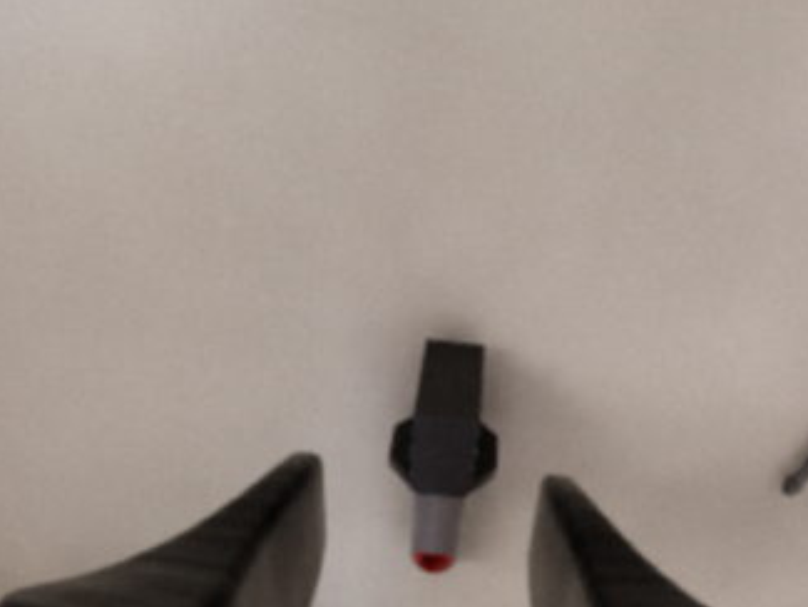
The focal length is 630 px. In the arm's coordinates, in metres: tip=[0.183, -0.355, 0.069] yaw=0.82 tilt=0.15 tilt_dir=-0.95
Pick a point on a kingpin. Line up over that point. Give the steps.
Kingpin: at (438, 424)
Going straight down, the gripper lands at: (435, 443)
Gap right in the picture ≈ 0.000 m
Gap up in the picture ≈ 0.006 m
Picture right, in the arm's axes = (cos(yaw), sin(yaw)) = (cos(0.82), sin(0.82)) = (0.682, 0.731)
Picture up, in the arm's axes = (-sin(yaw), cos(yaw)) = (-0.731, 0.682)
Move = gap right × picture right + gap up × picture up = 0.000 × (0.682, 0.731) + 0.006 × (-0.731, 0.682) = (-0.004, 0.004) m
New position = tip + move = (0.183, -0.355) + (-0.004, 0.004) = (0.179, -0.351) m
Length of the move = √((-0.004)² + 0.004²) = 0.006 m
Lined up before the move (within 0.02 m)? 0.006 < 0.02, so yes
